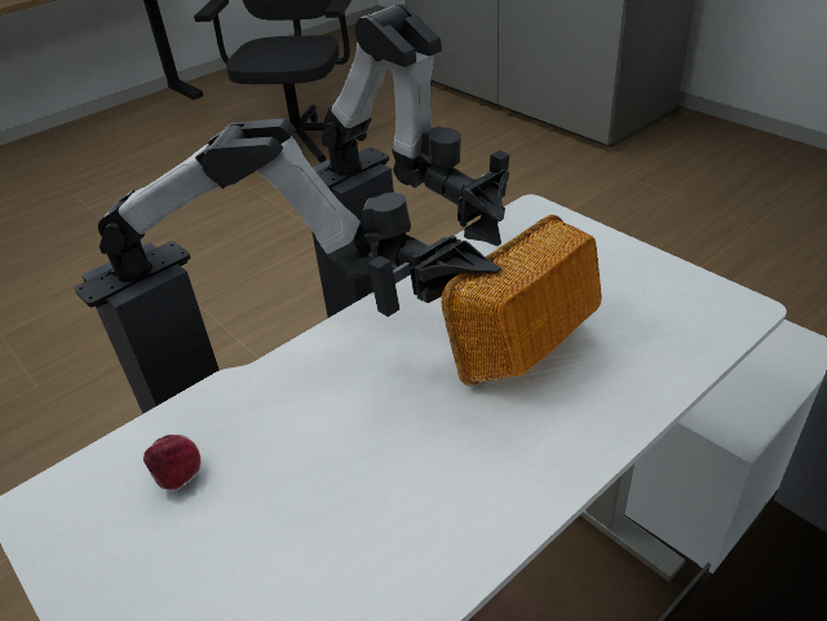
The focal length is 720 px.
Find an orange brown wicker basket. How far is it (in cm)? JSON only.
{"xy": [544, 267], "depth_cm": 109.4}
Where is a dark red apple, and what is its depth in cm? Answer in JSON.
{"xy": [180, 457], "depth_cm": 103.2}
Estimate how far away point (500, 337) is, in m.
1.065
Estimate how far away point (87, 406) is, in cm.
230.9
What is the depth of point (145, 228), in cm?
120.8
